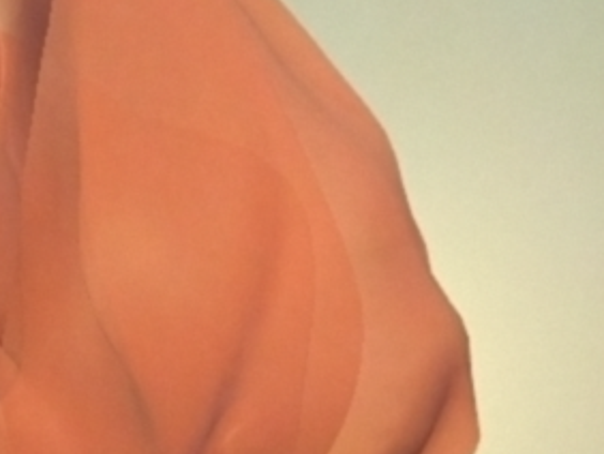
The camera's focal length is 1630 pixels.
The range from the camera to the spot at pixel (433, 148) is 252 millimeters.
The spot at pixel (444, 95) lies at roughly 256 millimeters from the camera.
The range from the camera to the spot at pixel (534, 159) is 252 millimeters.
